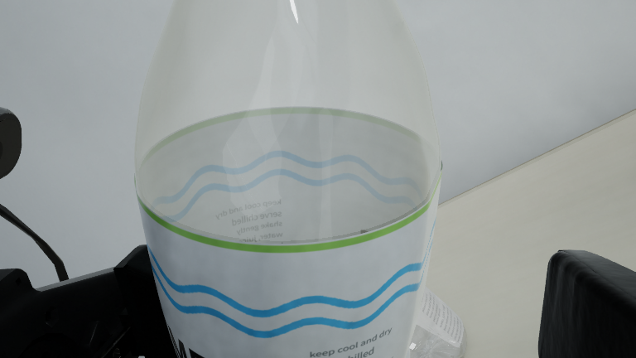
The camera sees the spot at [231, 307] at a depth of 14 centimeters.
The actual distance between the spot at [231, 307] and the spot at [71, 44] is close to 59 centimeters.
Between the spot at [580, 128] and the spot at [71, 44], the one lying at greater depth is the spot at [71, 44].
Relative to the camera, the spot at [283, 263] sits at a depth of 14 centimeters.
From where the picture was taken, the spot at [533, 334] is about 43 centimeters away.
Between the spot at [614, 68] and the spot at [69, 201], the one that comes first in depth is the spot at [614, 68].
